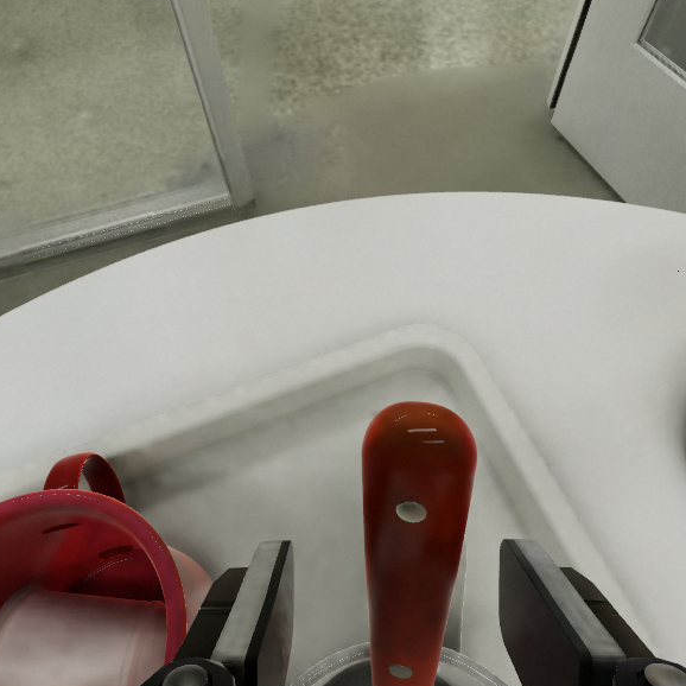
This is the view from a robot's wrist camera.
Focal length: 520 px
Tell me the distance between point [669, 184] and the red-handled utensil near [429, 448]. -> ~1.358 m
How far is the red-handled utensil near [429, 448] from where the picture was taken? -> ~0.077 m
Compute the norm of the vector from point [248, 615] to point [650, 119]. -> ~1.392 m
